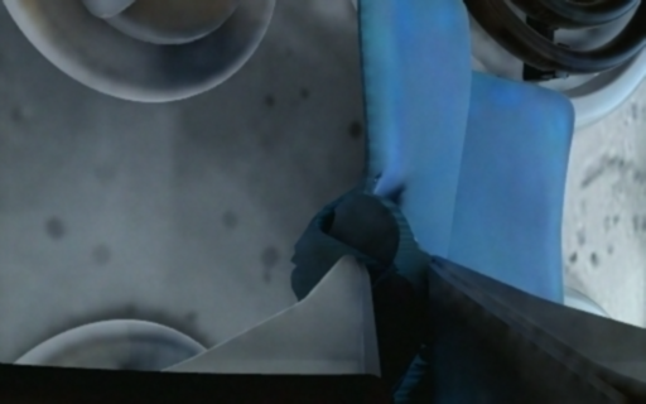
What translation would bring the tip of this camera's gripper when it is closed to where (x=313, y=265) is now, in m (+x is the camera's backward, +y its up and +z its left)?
(-0.001, 0.002, 0.011)

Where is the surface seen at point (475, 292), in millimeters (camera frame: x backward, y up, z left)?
(-77, -9, -15)

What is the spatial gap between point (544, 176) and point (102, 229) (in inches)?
3.96

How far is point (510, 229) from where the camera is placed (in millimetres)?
168

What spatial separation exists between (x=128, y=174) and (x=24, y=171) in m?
0.018

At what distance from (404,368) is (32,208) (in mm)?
69

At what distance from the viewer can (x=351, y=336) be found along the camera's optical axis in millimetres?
55

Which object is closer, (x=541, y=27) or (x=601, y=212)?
(x=541, y=27)

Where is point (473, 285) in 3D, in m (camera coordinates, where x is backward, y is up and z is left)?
(-0.079, -0.009, -0.016)

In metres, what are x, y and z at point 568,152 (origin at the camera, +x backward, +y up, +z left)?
(-0.182, 0.012, -0.059)

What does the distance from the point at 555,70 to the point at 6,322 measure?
0.437ft

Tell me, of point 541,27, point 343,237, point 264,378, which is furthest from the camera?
point 541,27

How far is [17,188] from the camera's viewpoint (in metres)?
0.126

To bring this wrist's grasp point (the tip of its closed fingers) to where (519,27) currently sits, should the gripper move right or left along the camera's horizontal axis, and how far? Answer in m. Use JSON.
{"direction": "right", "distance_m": 0.035}

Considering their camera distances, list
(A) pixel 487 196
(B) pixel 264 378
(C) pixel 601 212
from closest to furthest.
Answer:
(B) pixel 264 378, (A) pixel 487 196, (C) pixel 601 212

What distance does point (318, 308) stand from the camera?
0.066 meters

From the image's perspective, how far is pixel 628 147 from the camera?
231 millimetres

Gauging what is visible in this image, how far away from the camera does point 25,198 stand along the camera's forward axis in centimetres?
12.7

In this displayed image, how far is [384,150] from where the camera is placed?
109mm

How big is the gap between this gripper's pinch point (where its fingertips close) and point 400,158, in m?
0.018

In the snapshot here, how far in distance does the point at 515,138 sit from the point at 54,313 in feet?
0.341

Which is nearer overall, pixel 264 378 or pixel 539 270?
pixel 264 378

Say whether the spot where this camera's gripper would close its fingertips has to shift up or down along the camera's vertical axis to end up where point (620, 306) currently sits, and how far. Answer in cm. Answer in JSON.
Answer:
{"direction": "down", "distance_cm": 2.0}

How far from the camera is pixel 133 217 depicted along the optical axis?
13.8cm

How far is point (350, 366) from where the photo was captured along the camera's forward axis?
0.150 ft

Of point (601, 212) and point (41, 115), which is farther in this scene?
point (601, 212)

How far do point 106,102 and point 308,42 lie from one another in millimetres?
46
